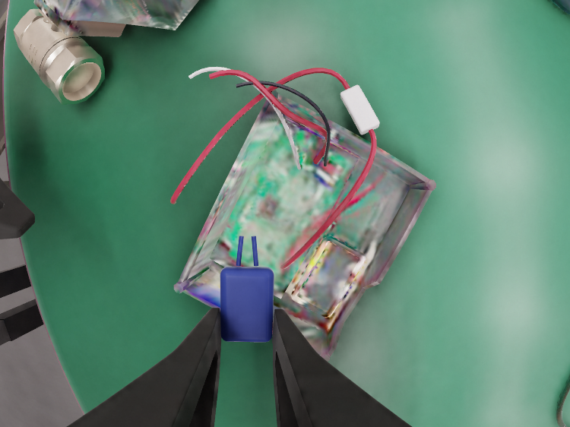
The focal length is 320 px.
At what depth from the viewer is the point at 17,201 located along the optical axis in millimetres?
103

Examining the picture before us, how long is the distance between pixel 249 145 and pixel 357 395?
0.096 metres

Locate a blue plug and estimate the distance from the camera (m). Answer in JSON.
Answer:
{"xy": [253, 302], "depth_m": 0.101}

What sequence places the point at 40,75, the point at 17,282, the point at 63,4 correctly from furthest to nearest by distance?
the point at 17,282 → the point at 40,75 → the point at 63,4

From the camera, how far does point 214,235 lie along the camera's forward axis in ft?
0.453

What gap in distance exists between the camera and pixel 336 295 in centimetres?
15.1

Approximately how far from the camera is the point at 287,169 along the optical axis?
138mm

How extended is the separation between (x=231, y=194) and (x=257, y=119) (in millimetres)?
33

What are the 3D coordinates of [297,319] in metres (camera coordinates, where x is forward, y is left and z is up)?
(0.153, -0.007, -0.053)

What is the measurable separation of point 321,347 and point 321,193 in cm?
7.2

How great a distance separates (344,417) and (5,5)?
33.25 inches

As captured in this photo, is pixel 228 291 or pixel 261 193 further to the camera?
pixel 261 193

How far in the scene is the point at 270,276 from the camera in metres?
0.101

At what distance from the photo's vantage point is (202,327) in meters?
0.084

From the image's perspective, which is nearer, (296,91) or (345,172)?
(296,91)

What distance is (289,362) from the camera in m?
0.069

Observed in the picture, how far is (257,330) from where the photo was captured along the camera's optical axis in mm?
102

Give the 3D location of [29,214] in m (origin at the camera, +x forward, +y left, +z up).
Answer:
(0.103, 0.108, 0.000)
